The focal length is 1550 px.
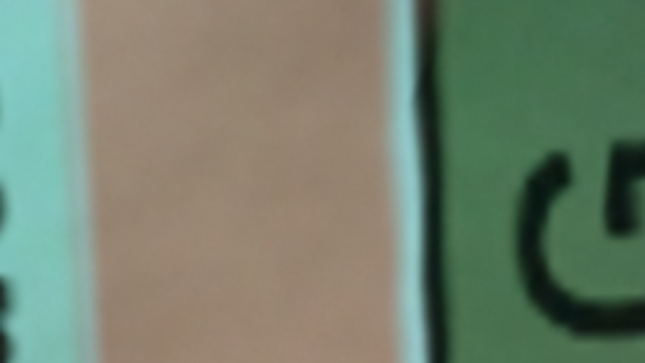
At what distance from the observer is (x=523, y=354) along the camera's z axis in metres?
0.056

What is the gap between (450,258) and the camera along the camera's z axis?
5.5 centimetres

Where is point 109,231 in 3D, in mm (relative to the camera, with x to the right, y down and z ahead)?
(-8, 2, 55)

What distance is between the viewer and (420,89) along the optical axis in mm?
54

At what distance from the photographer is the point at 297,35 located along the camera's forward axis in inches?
2.13

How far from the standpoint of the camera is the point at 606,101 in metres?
0.055

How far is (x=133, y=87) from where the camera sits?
0.178 ft

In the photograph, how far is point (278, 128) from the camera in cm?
5.5

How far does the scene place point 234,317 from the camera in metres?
0.055

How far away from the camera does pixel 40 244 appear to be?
5.5 cm
